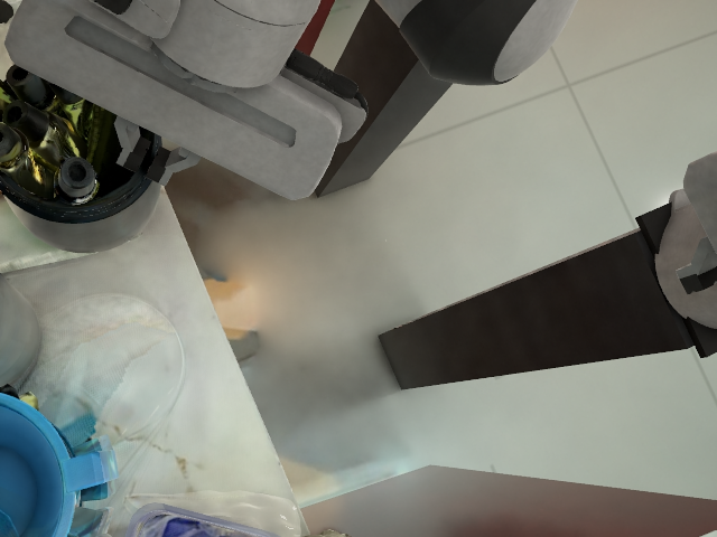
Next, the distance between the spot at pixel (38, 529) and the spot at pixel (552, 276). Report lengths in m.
approximately 0.757 metres
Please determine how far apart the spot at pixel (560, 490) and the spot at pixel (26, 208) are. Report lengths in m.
approximately 0.899 metres
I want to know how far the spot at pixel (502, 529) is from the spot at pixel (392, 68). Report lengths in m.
approximately 0.721 metres
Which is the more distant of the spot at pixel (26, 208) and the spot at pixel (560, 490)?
the spot at pixel (560, 490)
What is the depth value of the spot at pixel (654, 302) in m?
approximately 0.909 metres
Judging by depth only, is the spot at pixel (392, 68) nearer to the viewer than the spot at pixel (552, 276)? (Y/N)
N
